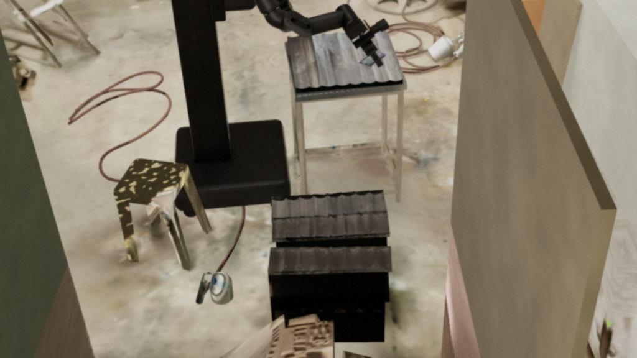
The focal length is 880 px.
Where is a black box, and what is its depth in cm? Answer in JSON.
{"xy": [357, 205], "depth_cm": 375.1}
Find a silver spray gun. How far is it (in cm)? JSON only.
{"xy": [215, 282], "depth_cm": 384.0}
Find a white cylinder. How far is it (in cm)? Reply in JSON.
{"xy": [440, 46], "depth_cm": 540.4}
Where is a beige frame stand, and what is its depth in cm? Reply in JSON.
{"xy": [298, 128], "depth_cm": 409.2}
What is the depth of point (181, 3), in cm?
384.6
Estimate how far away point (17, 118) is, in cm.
254.4
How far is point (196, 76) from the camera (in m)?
4.074
